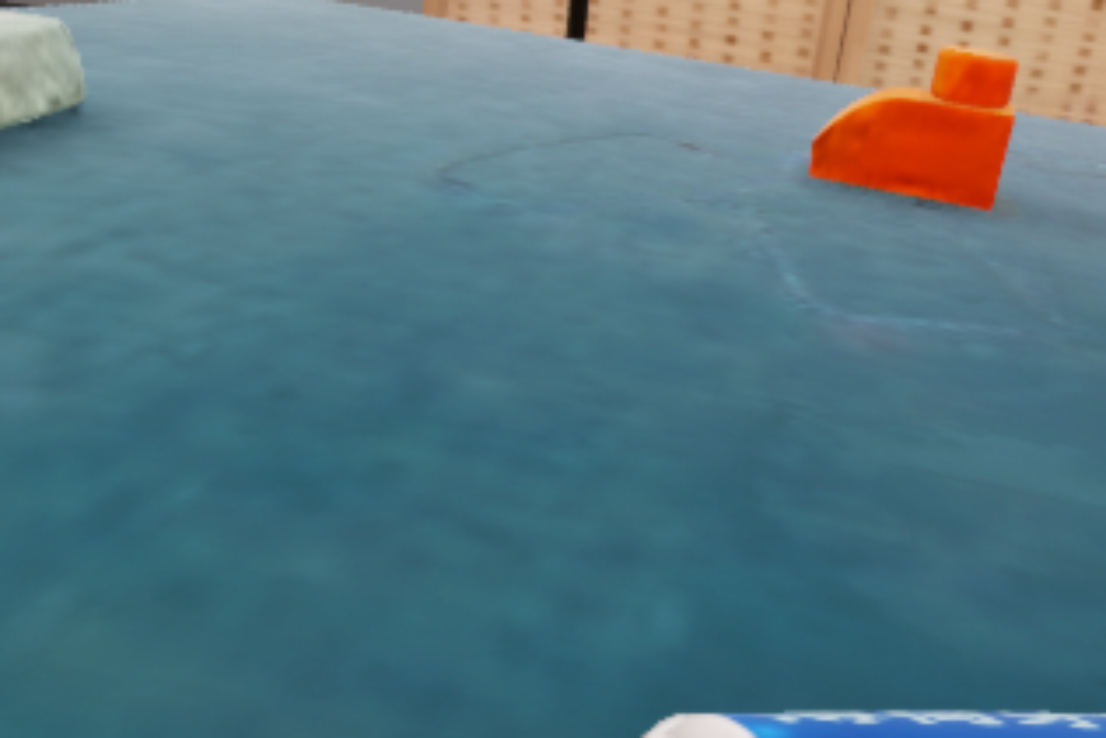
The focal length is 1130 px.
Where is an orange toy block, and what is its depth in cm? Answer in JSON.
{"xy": [957, 131], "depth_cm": 37.4}
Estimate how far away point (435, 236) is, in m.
0.276
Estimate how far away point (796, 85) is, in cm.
60.1
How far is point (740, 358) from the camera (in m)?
0.227
